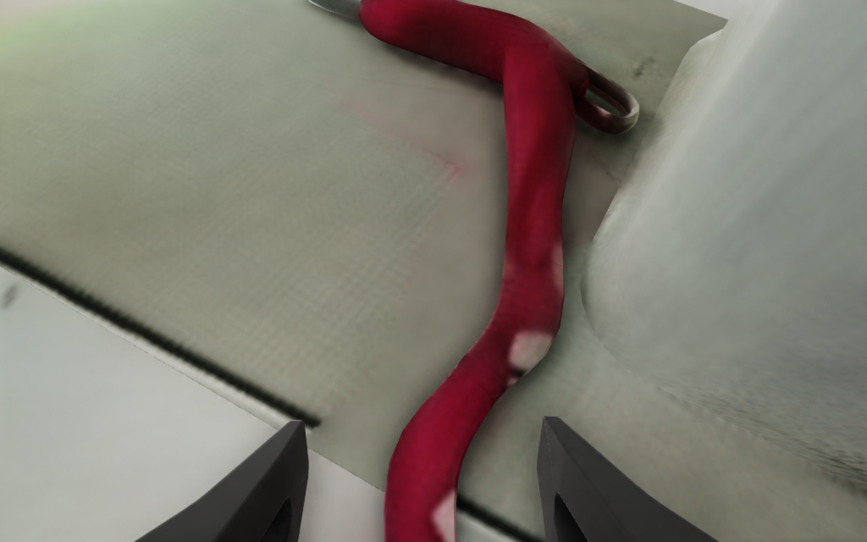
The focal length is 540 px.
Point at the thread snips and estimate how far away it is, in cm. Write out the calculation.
Location: (457, 24)
Edges: (467, 71), (493, 9)
Size in the image = √((493 − 467)² + (71 − 9)²) = 67 px
Physical size ≈ 2.3 cm
Depth = focal length × physical size / size in the image = 540 × 2.3 / 67 = 18.5 cm
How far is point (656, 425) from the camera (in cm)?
13.0
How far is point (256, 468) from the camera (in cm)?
8.7
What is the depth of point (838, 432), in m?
0.111
